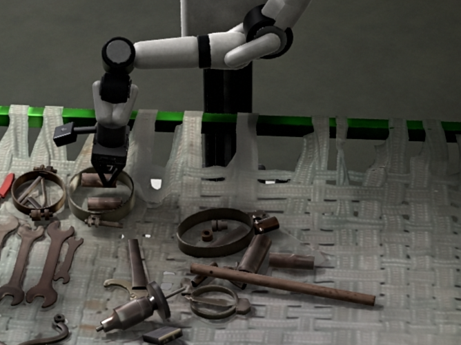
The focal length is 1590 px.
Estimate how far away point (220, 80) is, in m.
3.305
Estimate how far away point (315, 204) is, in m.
3.048
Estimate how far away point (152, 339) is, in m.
2.744
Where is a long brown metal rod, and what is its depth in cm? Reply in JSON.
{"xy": [347, 294], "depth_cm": 281.1}
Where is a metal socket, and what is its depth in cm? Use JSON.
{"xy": [277, 260], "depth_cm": 290.5}
